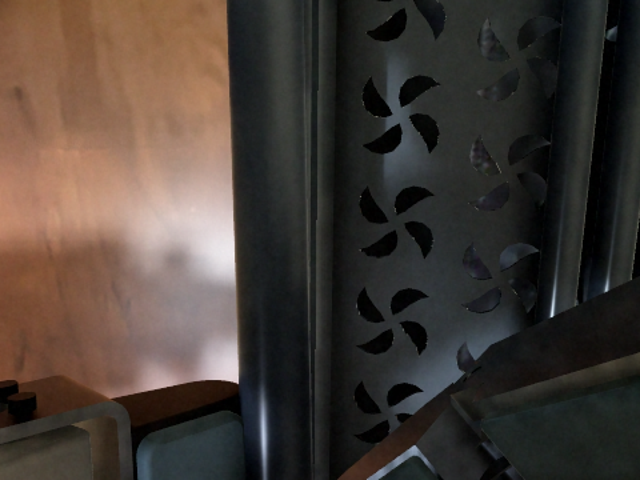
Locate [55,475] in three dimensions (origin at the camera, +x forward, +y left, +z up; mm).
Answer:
(88, 37, -33)

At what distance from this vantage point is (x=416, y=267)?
0.719ft

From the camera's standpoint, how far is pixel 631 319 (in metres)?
0.071

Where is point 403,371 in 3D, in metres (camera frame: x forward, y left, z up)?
(0.229, -0.030, -0.047)

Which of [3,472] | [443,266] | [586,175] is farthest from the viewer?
[443,266]

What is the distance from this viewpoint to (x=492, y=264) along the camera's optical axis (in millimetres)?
215

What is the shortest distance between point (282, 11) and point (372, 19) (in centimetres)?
11.3

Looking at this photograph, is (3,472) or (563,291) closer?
(3,472)

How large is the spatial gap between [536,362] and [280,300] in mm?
40

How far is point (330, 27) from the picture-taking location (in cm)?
19.3

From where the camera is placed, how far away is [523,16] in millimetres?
196

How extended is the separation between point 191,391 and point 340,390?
0.128 metres

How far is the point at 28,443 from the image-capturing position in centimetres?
8.7

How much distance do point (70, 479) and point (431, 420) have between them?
0.055 metres

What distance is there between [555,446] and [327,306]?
0.472 feet

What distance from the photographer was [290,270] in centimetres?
10.2

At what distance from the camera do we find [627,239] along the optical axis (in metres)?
0.195

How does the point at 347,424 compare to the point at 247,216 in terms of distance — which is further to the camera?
the point at 347,424

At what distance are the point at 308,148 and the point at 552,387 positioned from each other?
0.118 meters

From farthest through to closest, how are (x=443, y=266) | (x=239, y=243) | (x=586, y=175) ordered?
(x=443, y=266) → (x=586, y=175) → (x=239, y=243)

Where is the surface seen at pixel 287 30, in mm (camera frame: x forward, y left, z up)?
(98, 5, 32)

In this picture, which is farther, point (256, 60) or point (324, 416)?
point (324, 416)

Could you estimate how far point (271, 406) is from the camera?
10.3cm
